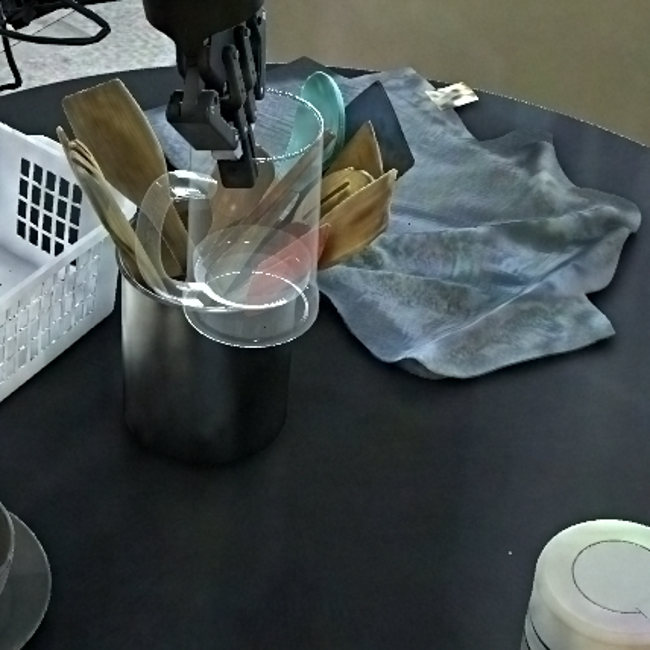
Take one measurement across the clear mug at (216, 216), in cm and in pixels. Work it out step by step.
Actual size ~ 12.3 cm
Endpoints: (138, 214), (318, 219)
Size in the image = sqrt((318 - 138)**2 + (219 - 214)**2) = 180 px
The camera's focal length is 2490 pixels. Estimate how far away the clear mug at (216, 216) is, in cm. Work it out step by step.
Depth = focal length * actual size / size in the image = 2490 * 12.3 / 180 = 170.2 cm
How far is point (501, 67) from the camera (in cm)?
272.0
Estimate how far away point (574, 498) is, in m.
1.88
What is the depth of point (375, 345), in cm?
200.6
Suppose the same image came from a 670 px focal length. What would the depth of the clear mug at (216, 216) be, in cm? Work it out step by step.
Depth = focal length * actual size / size in the image = 670 * 12.3 / 180 = 45.8 cm
